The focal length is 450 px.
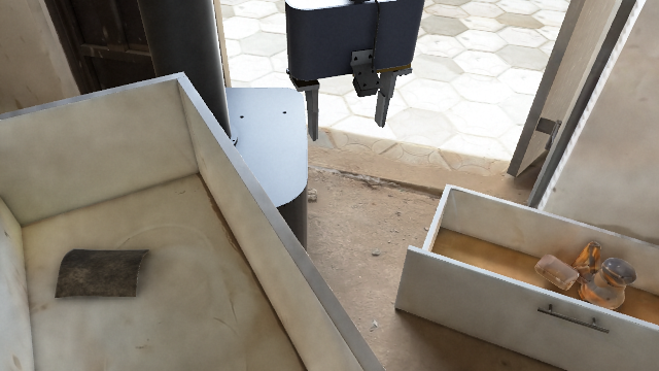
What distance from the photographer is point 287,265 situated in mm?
536

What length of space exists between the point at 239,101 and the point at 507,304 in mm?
963

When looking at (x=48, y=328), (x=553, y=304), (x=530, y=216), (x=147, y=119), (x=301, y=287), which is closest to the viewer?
(x=301, y=287)

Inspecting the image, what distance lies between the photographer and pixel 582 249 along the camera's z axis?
1.417 m

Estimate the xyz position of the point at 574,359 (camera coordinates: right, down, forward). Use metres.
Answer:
(0.640, 0.454, 1.189)

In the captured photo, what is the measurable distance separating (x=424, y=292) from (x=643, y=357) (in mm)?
533

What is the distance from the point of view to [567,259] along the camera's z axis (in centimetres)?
145.6

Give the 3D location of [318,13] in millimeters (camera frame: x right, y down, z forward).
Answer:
(-11, -176, 468)

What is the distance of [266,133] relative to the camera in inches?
50.99

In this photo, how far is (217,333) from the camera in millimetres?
674

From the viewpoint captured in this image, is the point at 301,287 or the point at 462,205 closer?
the point at 301,287

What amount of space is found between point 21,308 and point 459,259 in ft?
3.902

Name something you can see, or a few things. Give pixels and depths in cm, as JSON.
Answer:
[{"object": "dark brown curved sheet", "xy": [80, 270], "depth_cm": 72.5}]

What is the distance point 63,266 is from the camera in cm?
73.1

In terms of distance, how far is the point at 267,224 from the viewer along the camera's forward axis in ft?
1.835

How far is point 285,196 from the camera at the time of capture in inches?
43.55

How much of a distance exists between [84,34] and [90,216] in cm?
115.8

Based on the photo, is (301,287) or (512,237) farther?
(512,237)
